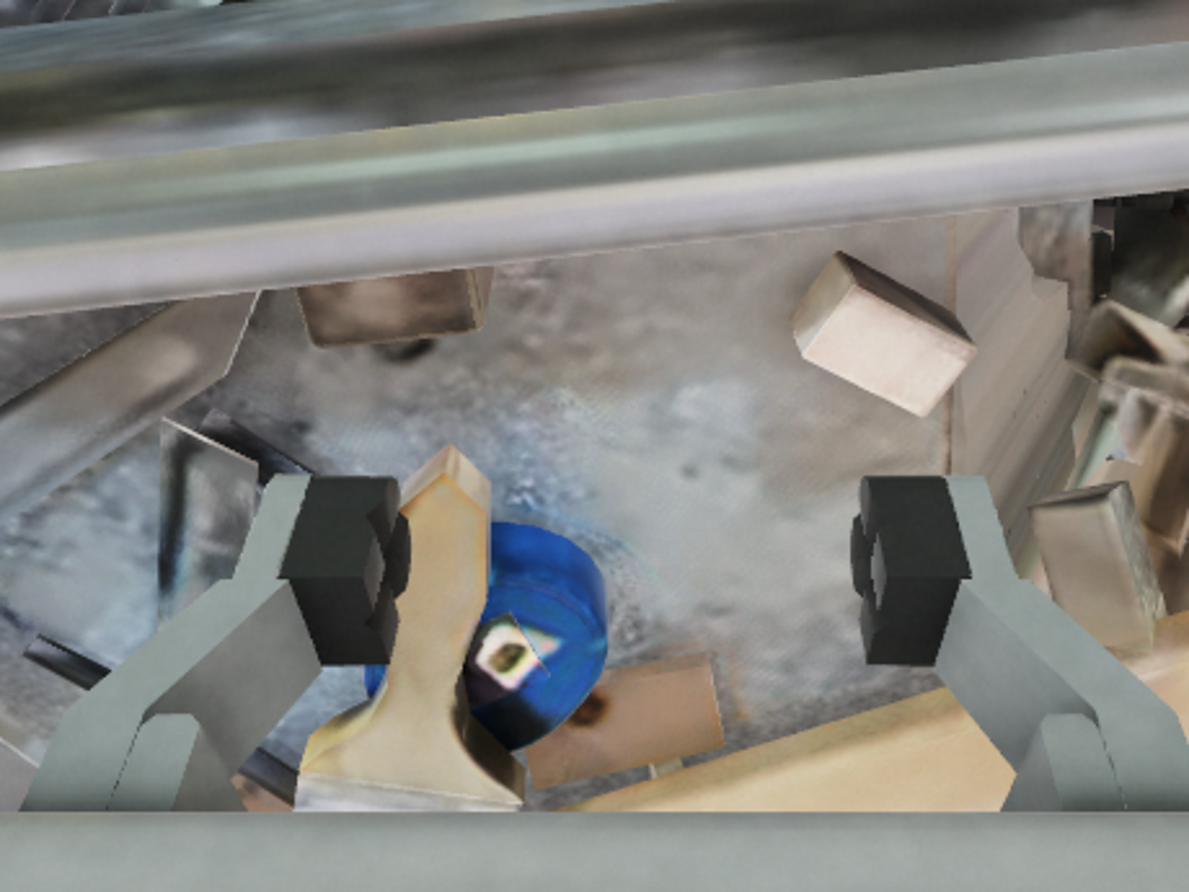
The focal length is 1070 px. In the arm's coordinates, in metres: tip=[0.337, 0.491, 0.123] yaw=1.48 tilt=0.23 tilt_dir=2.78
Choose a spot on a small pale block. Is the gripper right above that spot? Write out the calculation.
Small pale block: pixel (846, 337)
Going straight down, the gripper lands at: (609, 145)
Gap right in the image ≈ 0.059 m
Gap up in the image ≈ -0.044 m
Image right, in the arm's axes = (cos(yaw), sin(yaw)) = (cos(1.48), sin(1.48)) = (0.091, 0.996)
Image up, in the arm's axes = (-sin(yaw), cos(yaw)) = (-0.996, 0.091)
Move = gap right × image right + gap up × image up = 0.059 × (0.091, 0.996) + (-0.044) × (-0.996, 0.091) = (0.049, 0.055) m
Target = tip + move = (0.337, 0.491) + (0.049, 0.055) = (0.386, 0.546) m
Length of the move = √(0.049² + 0.055²) = 0.074 m
Lined up (within 0.02 m)? 0.074 ≥ 0.02, so no
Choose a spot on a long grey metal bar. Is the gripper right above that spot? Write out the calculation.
Long grey metal bar: pixel (1050, 73)
Going straight down, the gripper lands at: (609, 145)
Gap right in the image ≈ 0.058 m
Gap up in the image ≈ 0.046 m
Image right, in the arm's axes = (cos(yaw), sin(yaw)) = (cos(1.48), sin(1.48)) = (0.091, 0.996)
Image up, in the arm's axes = (-sin(yaw), cos(yaw)) = (-0.996, 0.091)
Move = gap right × image right + gap up × image up = 0.058 × (0.091, 0.996) + 0.046 × (-0.996, 0.091) = (-0.041, 0.062) m
Target = tip + move = (0.337, 0.491) + (-0.041, 0.062) = (0.296, 0.553) m
Length of the move = √((-0.041)² + 0.062²) = 0.074 m
Lined up (within 0.02 m)? 0.074 ≥ 0.02, so no
